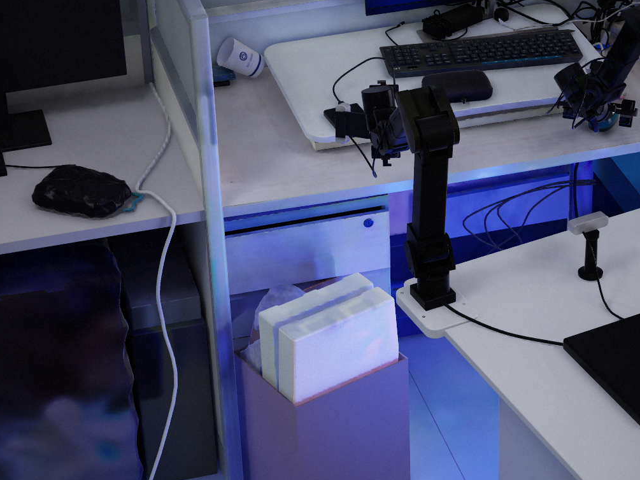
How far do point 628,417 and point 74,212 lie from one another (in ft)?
4.15

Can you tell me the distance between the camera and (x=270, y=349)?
4.17 meters

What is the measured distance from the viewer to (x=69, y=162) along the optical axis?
4.24 meters

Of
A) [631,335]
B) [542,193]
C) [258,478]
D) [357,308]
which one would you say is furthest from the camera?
[542,193]

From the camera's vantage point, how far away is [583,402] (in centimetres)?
344.8

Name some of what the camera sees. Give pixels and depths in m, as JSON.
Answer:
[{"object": "black keyboard", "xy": [458, 60], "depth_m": 4.404}, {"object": "paper cup", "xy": [244, 64], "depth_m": 4.490}, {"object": "white cabinet drawer", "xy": [358, 233], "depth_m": 4.335}, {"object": "power brick", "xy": [437, 27], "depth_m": 4.519}]

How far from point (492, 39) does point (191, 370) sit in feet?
3.35

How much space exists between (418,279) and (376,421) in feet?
2.28

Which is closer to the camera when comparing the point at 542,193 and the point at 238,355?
the point at 238,355

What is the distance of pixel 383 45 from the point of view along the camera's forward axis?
4526 mm

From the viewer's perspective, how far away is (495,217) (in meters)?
4.90

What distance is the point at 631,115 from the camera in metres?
4.16

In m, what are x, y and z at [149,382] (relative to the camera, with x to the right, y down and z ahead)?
(-0.374, 0.315, 4.325)

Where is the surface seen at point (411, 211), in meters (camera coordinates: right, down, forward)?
(0.229, -0.071, 4.902)

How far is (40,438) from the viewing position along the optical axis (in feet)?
14.10

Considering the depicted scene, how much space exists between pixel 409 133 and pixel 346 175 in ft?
2.25

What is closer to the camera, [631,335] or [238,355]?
[631,335]

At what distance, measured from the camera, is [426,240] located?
361.9cm
